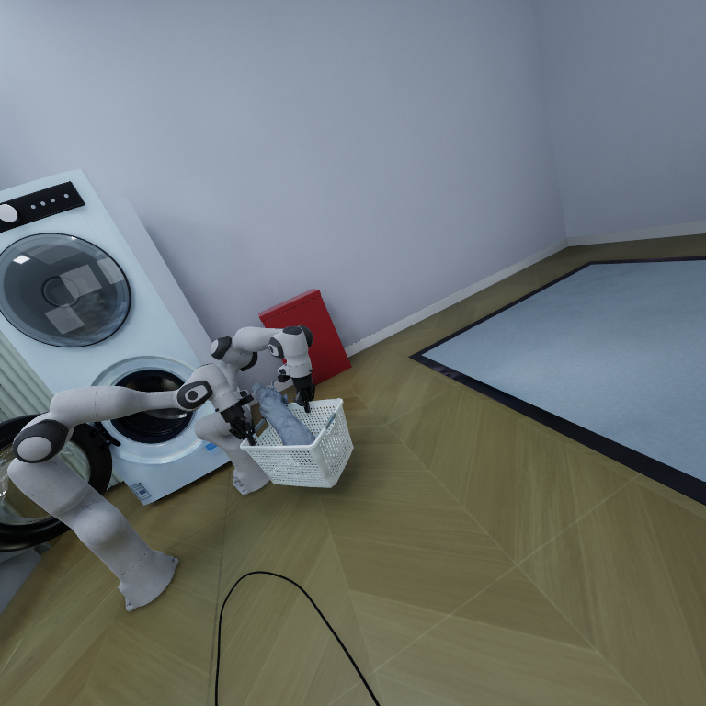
1. Is the blue-gray cloth @ (x=278, y=415) further away from the camera than the spot at pixel (x=401, y=350)?
no
2. Distance of the white plastic basket @ (x=315, y=449) from the lens? Give it in feet. Leave out the unit.
3.3
3. What's the camera's distance to the washing machine door @ (x=62, y=288)? Give it in feet. Leave out the unit.
4.1
4. The spot at pixel (x=325, y=285) nearer to the lens than the spot at pixel (x=77, y=285)?
no
5. Estimate how far from the lens the spot at pixel (x=17, y=303) is. Give it in feet. Leave out the unit.
4.0
6. does the spot at pixel (x=443, y=307) exceed 6 ft in distance from the camera
yes
